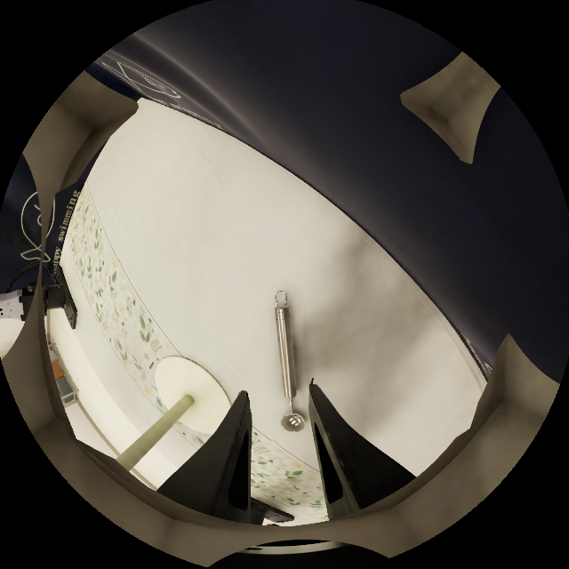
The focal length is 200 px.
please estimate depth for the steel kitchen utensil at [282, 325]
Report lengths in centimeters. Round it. About 20 cm.
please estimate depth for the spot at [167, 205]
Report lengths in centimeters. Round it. About 23 cm.
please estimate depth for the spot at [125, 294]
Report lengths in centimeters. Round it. About 26 cm.
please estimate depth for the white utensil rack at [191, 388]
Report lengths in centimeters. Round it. About 24 cm.
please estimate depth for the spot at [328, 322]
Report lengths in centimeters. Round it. About 21 cm.
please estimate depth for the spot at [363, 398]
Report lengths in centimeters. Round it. About 20 cm.
